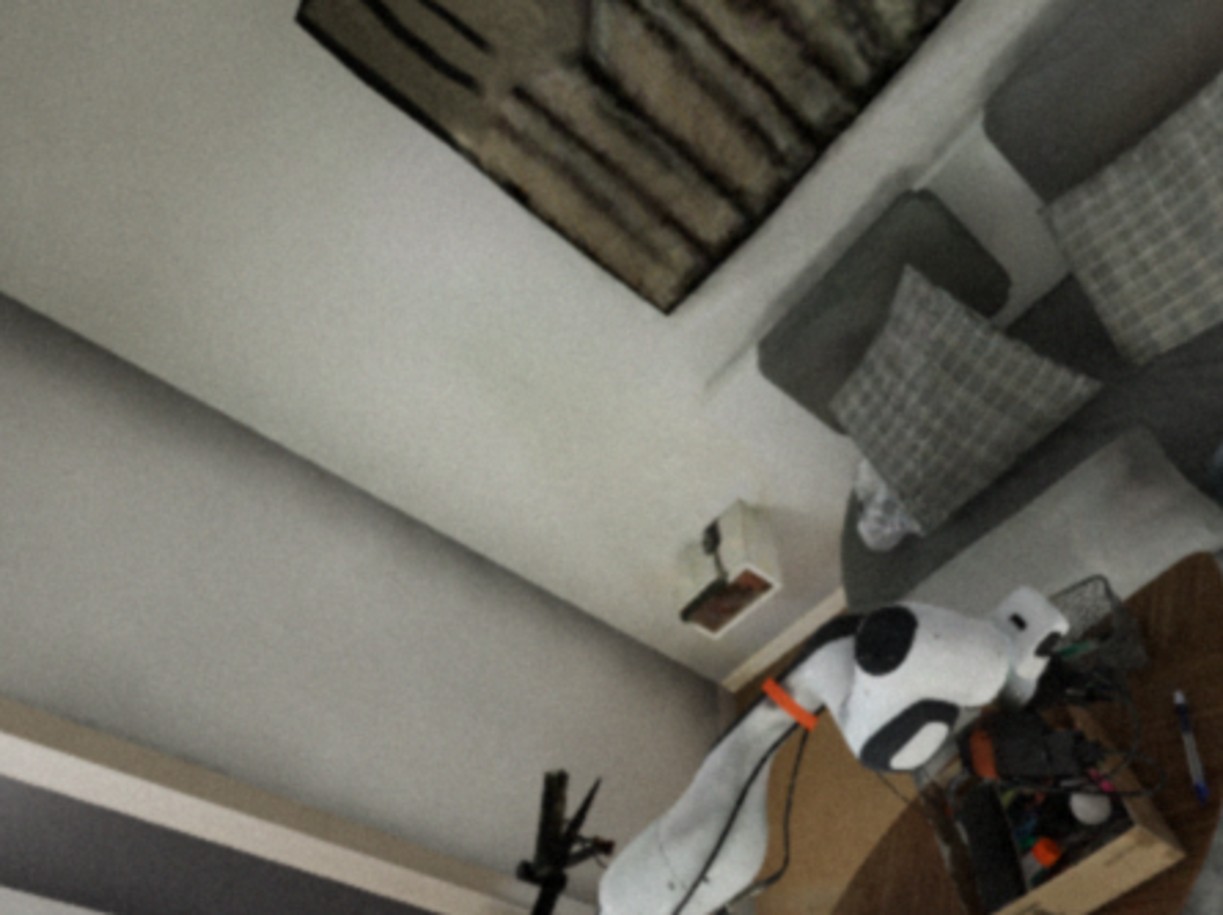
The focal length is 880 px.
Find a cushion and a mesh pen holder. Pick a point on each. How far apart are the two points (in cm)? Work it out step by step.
Cushion: at (922, 419), depth ≈ 204.7 cm
Mesh pen holder: at (1130, 625), depth ≈ 109.8 cm
Difference across the image ≈ 40.2 cm
Depth difference = 204.7 − 109.8 = 94.9 cm
Total distance = √(difference across the image² + depth difference²) = √(40.2² + 94.9²) = 103.1 cm
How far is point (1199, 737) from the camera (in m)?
1.02
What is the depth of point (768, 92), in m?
2.11
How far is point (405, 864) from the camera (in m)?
2.08
